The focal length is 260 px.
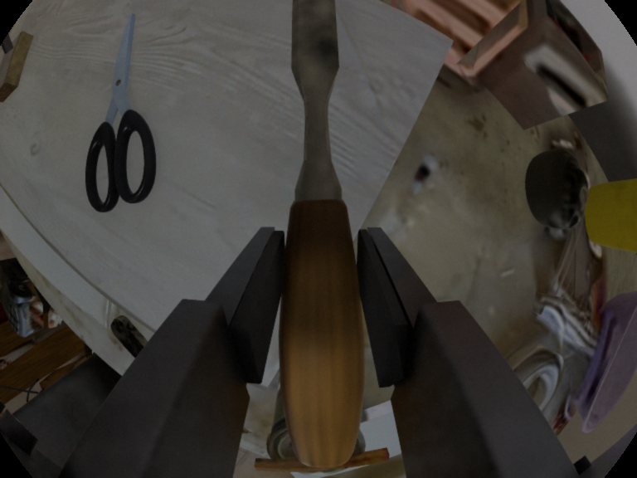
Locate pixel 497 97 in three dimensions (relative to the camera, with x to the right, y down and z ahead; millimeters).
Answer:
(201, -159, 208)

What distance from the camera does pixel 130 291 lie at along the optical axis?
16.8cm

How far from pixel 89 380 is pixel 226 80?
40.0 cm

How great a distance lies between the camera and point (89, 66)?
0.135 metres

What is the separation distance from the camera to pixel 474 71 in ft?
0.664

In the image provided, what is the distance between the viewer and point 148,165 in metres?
0.142

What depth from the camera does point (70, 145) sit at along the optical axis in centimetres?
14.8

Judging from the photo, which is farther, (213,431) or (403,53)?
(403,53)

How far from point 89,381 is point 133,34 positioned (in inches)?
16.29

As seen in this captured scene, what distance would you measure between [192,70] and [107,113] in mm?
82

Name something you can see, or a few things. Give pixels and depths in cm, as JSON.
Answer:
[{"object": "wooden handled chisel", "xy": [320, 258], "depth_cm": 6.4}, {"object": "dark pot", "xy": [566, 183], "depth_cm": 17.0}, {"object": "black handled scissors", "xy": [133, 122], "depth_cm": 13.7}, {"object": "lilac basin", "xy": [579, 366], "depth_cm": 22.8}]

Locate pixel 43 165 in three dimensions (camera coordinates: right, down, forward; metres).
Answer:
(-0.290, -0.077, 0.149)

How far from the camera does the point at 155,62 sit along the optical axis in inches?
5.49

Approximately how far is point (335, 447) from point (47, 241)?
0.314 metres

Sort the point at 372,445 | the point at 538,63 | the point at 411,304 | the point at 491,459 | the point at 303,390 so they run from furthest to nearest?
the point at 372,445 → the point at 538,63 → the point at 303,390 → the point at 411,304 → the point at 491,459

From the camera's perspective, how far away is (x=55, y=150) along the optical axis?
14.8 cm

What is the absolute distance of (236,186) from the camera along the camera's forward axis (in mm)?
156

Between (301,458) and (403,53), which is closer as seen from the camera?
(301,458)
